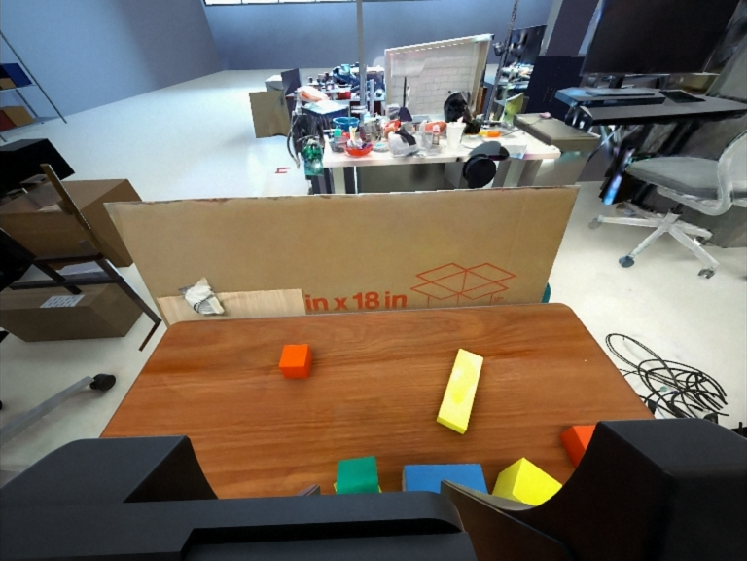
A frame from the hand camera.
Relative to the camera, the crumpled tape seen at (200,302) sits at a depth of 39.1 cm.
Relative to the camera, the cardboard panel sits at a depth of 35.4 cm.
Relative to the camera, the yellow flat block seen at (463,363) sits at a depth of 31.3 cm.
